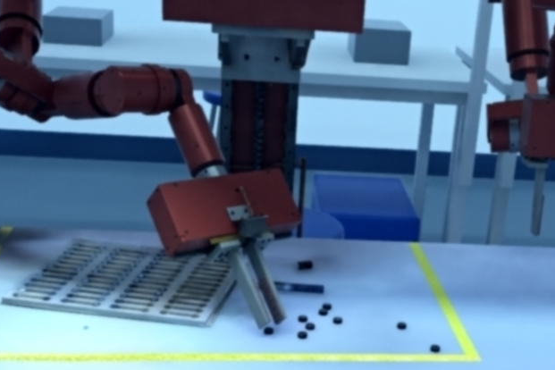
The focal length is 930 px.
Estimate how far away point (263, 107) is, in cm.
172.0
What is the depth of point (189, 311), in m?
1.081
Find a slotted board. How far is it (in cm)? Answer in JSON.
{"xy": [74, 283], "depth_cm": 112.9}
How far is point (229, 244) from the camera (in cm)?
104.3
